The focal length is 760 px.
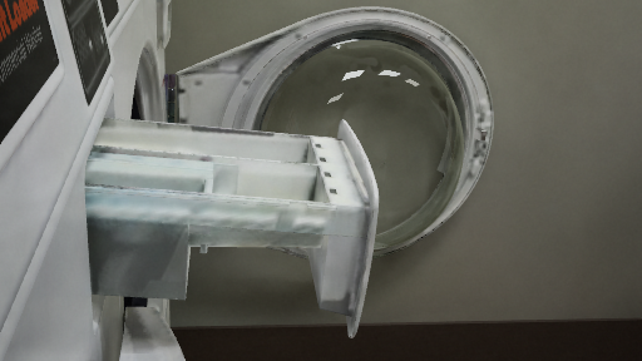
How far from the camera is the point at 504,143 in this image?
1507 mm

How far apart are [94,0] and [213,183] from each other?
13.2cm

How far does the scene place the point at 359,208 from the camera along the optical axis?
1.370ft

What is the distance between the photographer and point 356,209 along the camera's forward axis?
418 millimetres

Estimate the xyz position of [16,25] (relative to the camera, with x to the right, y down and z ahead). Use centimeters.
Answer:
(-11.2, -5.7, 28.1)

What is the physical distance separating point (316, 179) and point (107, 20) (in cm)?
23.2

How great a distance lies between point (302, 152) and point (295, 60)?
0.75m

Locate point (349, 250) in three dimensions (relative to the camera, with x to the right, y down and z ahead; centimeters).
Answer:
(1.6, 3.9, 42.7)

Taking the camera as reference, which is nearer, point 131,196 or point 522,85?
point 131,196

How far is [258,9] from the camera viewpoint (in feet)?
4.41

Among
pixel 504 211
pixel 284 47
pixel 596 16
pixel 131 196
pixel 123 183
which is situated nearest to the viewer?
pixel 131 196

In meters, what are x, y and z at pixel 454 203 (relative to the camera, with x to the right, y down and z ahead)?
(0.257, 0.045, 1.460)

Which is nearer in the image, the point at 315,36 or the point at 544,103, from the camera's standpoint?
the point at 315,36

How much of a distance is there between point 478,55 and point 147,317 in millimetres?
1046

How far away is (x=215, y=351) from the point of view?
159.6 centimetres

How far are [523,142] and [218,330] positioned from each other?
0.73m

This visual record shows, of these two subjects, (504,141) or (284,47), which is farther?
(504,141)

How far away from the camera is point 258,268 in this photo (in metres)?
1.54

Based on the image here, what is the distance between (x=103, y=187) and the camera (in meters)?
0.40

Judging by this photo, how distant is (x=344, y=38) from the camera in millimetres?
1264

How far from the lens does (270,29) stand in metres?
1.36

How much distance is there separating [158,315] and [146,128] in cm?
13.5

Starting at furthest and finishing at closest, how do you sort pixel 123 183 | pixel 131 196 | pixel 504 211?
pixel 504 211
pixel 123 183
pixel 131 196
